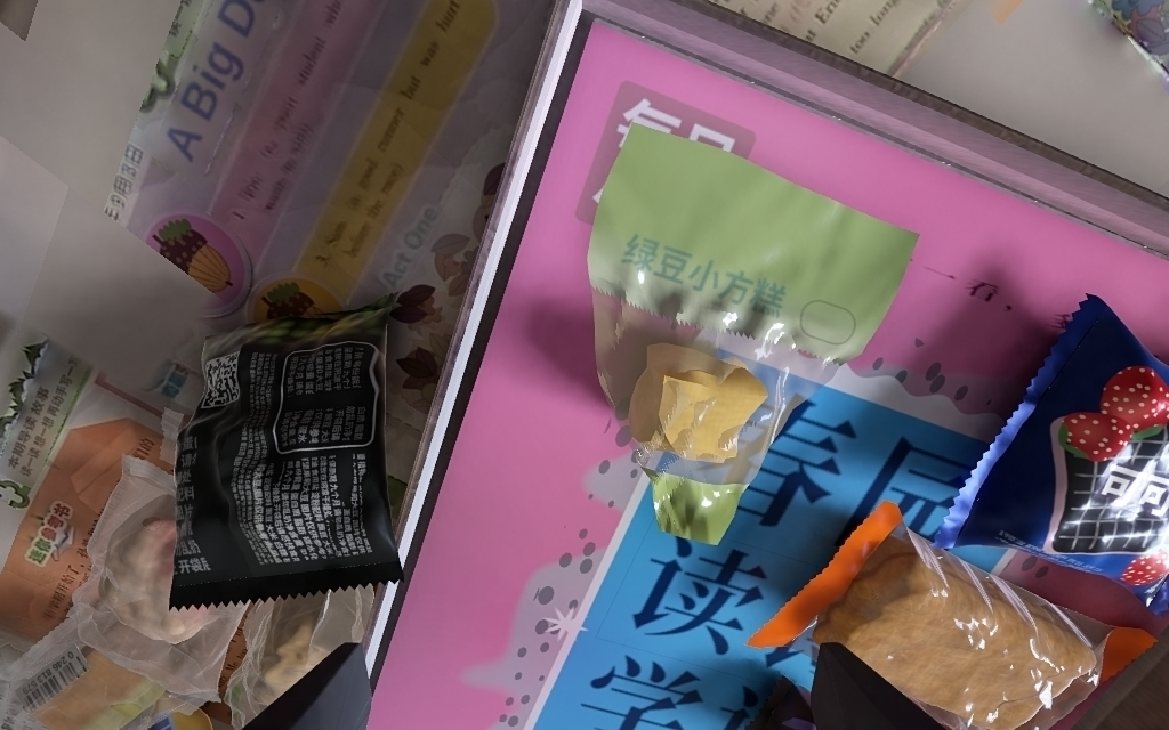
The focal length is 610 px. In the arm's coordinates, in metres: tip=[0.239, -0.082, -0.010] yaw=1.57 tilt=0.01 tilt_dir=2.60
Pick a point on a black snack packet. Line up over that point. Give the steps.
Black snack packet: at (255, 423)
Going straight down, the gripper lands at: (587, 446)
Error right in the image ≈ -0.079 m
Error up in the image ≈ 0.019 m
Image right, in the arm's axes = (cos(yaw), sin(yaw)) = (cos(1.57), sin(1.57)) = (0.001, 1.000)
Image up, in the arm's axes = (-sin(yaw), cos(yaw)) = (-1.000, 0.001)
Move = error right × image right + error up × image up = -0.079 × (0.001, 1.000) + 0.019 × (-1.000, 0.001) = (-0.019, -0.079) m
Target = tip + move = (0.239, -0.082) + (-0.019, -0.079) = (0.220, -0.161) m
Distance to move = √((-0.019)² + (-0.079)²) = 0.081 m
Already lined up (within 0.02 m)? 0.081 ≥ 0.02, so no
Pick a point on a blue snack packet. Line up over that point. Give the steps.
Blue snack packet: at (1049, 479)
Going straight down, the gripper lands at: (587, 446)
Error right in the image ≈ 0.113 m
Error up in the image ≈ 0.003 m
Image right, in the arm's axes = (cos(yaw), sin(yaw)) = (cos(1.57), sin(1.57)) = (0.001, 1.000)
Image up, in the arm's axes = (-sin(yaw), cos(yaw)) = (-1.000, 0.001)
Move = error right × image right + error up × image up = 0.113 × (0.001, 1.000) + 0.003 × (-1.000, 0.001) = (-0.003, 0.113) m
Target = tip + move = (0.239, -0.082) + (-0.003, 0.113) = (0.236, 0.031) m
Distance to move = √((-0.003)² + 0.113²) = 0.113 m
Already lined up (within 0.02 m)? 0.113 ≥ 0.02, so no
